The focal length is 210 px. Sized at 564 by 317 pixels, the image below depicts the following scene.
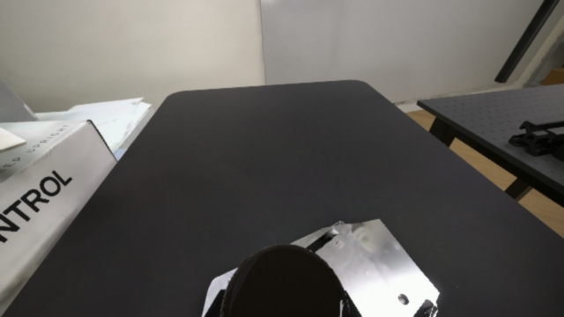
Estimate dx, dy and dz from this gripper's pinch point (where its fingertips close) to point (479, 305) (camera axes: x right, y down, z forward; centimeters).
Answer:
(21.3, 6.5, 8.7)

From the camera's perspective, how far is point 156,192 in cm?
36.1

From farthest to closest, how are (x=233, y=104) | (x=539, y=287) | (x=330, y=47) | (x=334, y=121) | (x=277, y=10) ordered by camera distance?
(x=330, y=47), (x=277, y=10), (x=233, y=104), (x=334, y=121), (x=539, y=287)

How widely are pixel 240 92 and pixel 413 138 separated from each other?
0.527m

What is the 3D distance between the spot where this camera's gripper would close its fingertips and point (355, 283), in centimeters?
12.3

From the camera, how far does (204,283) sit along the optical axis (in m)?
0.247

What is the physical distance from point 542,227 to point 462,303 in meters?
0.194

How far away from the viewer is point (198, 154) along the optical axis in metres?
0.441

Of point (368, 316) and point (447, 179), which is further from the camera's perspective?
point (447, 179)

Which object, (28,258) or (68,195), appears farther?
(68,195)

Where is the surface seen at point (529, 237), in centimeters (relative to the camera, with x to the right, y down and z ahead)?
(33.7, 10.8, 28.2)

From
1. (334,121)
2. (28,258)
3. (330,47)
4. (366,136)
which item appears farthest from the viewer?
(330,47)

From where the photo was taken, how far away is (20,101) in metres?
0.553

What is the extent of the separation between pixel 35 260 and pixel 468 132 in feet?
2.648

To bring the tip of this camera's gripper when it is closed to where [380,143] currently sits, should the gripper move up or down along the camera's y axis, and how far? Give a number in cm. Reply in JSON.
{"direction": "up", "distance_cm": 12.6}

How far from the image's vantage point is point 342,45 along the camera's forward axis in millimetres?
1480

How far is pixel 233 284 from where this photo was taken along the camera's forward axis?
10.5cm

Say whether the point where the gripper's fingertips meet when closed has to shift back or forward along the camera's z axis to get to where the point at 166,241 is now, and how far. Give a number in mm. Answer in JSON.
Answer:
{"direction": "forward", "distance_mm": 152}

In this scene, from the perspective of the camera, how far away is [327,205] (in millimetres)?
331

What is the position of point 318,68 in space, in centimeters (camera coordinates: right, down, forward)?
(27.1, -66.9, 153.0)

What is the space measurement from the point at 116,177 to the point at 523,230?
26.12 inches

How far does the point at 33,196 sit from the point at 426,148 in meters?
0.678

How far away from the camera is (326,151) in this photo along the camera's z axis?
1.445 feet

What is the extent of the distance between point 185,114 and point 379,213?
0.546m

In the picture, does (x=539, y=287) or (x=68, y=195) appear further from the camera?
(x=68, y=195)

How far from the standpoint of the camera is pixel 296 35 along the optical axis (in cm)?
135.0

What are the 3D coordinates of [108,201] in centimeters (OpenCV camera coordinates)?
(-29.2, 7.2, 34.8)
